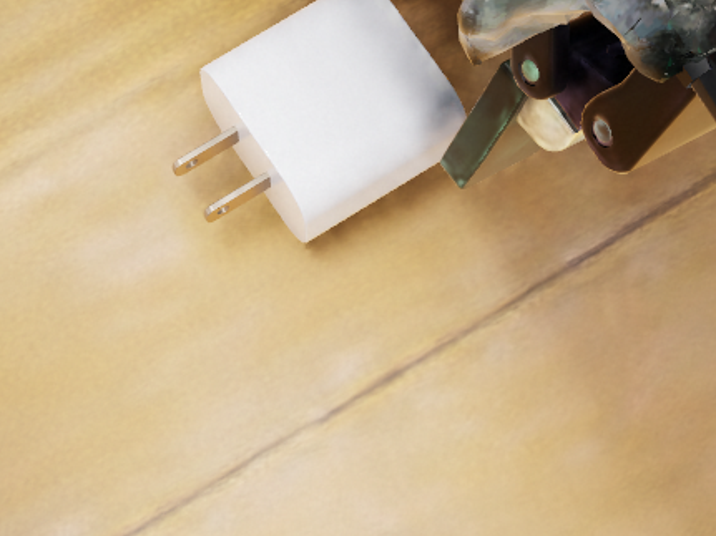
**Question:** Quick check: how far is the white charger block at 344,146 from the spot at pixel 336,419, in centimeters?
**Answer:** 6

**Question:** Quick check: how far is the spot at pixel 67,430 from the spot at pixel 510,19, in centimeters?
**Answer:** 23

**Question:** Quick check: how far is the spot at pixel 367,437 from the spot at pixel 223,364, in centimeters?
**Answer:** 3

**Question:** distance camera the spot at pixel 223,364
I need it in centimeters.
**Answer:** 49

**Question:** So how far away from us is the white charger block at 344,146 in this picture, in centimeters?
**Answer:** 48

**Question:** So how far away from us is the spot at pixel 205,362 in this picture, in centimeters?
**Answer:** 49

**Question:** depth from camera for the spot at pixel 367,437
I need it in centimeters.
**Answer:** 49

